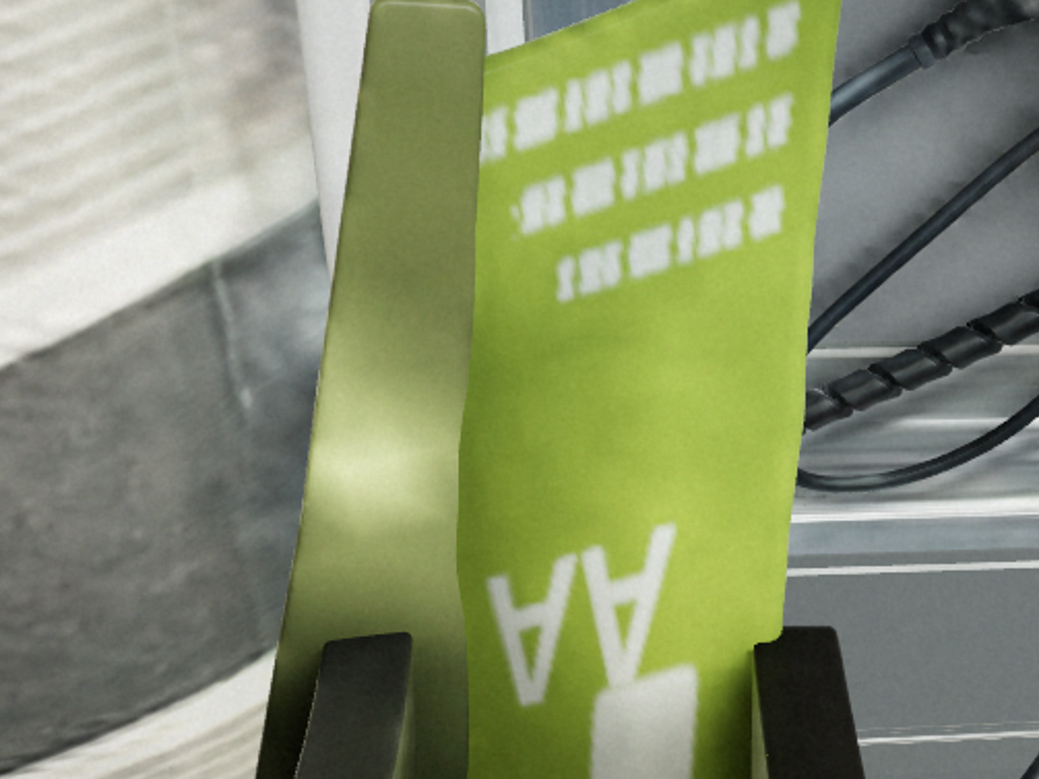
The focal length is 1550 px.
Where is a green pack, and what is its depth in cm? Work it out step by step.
Pixel: (533, 439)
Opposite edges: (312, 427), (796, 475)
Size in pixels = √((796 − 312)² + (475 − 427)²) = 486 px
True size ≈ 3.7 cm
Distance from the camera = focal length × true size ÷ size in pixels = 1550 × 3.7 ÷ 486 = 11.8 cm
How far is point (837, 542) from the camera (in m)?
0.376
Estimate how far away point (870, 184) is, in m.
0.344
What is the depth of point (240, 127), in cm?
23.0
